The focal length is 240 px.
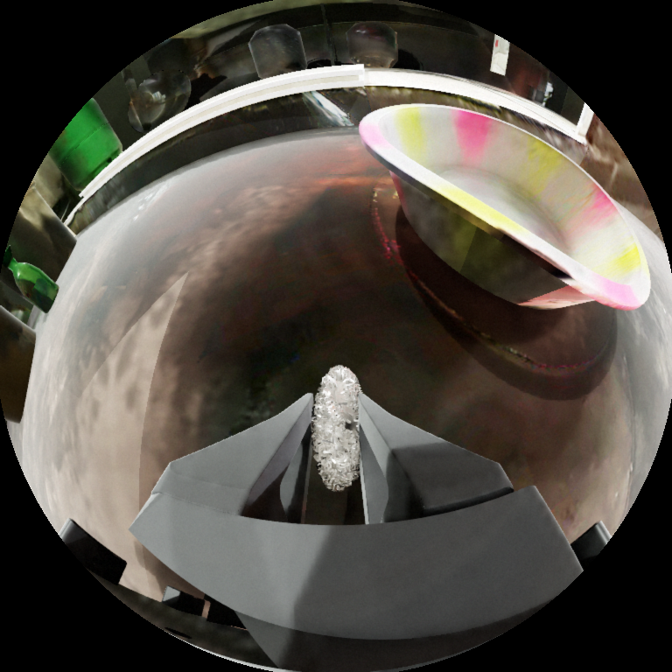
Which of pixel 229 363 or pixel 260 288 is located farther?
pixel 260 288

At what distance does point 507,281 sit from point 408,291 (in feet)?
0.273

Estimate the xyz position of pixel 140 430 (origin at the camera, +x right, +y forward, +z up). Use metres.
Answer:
(-0.197, 0.166, -0.095)

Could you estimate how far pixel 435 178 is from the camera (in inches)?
3.86

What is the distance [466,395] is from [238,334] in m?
0.190

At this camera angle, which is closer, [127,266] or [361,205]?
[361,205]

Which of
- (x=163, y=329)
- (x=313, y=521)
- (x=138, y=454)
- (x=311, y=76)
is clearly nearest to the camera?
(x=313, y=521)

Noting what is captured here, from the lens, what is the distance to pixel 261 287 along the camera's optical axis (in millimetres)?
209

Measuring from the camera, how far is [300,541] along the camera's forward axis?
2.3 cm

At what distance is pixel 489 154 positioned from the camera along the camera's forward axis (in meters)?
0.210

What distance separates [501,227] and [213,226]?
0.317 meters

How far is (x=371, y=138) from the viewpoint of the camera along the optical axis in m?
0.125

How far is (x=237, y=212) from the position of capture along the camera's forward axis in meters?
0.268

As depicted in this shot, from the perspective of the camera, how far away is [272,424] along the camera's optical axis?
0.061 metres

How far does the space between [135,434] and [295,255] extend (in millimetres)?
251

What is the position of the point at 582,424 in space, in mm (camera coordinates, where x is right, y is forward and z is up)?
(225, 118, -81)

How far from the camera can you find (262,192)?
280 millimetres
